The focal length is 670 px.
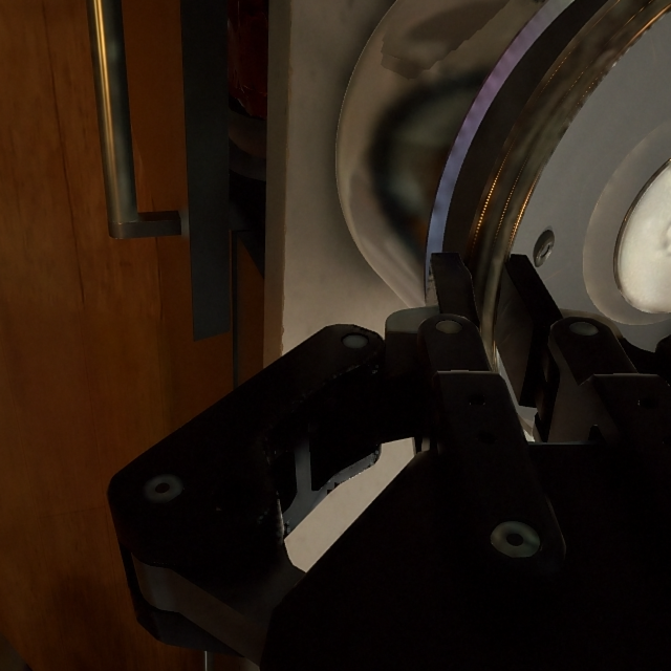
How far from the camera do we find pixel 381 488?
0.378m

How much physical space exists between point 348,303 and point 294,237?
4.4 cm

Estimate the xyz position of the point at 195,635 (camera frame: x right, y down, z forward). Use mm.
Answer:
(-20, 43, 96)

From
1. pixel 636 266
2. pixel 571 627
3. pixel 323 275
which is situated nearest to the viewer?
pixel 571 627

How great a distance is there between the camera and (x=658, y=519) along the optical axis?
3.27 inches

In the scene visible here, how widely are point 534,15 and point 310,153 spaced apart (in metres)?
0.123

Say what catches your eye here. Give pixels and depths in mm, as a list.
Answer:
- dark panel [181, 78]: 283 mm

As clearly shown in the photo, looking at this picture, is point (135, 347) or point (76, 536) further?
point (76, 536)

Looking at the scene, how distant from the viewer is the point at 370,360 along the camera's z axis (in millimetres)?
120

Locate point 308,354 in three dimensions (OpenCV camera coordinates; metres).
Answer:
(-0.005, 0.003, 0.119)

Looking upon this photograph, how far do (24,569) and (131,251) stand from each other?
78.1 centimetres

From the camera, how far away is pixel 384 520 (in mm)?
89

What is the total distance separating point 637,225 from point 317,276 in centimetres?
14.1

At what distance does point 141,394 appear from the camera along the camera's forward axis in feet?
4.422

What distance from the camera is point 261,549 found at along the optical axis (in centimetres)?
8.7

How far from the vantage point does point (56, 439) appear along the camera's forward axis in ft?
4.378

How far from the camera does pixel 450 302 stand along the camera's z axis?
0.471ft

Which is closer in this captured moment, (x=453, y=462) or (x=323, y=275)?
(x=453, y=462)
